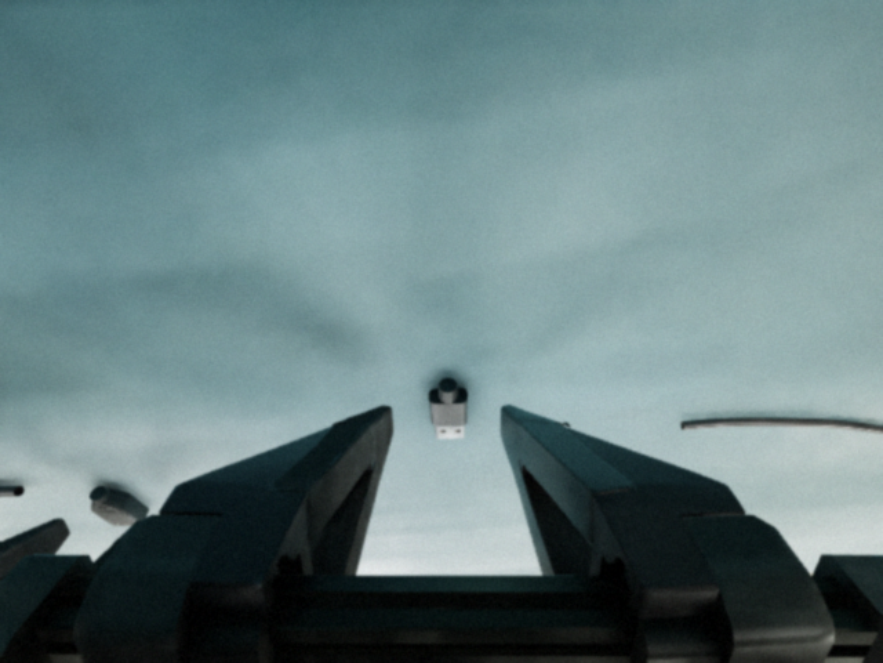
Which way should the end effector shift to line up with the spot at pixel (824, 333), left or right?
right
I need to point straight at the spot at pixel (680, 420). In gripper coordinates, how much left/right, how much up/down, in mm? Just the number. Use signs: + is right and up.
[96, -24]
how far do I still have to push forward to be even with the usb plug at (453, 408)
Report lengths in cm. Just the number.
1.4
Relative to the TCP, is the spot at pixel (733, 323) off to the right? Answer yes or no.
yes
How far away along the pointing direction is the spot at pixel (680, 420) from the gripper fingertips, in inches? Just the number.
1.3
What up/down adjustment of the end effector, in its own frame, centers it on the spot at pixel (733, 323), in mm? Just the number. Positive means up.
32
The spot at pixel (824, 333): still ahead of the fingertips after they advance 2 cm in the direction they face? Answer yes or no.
no
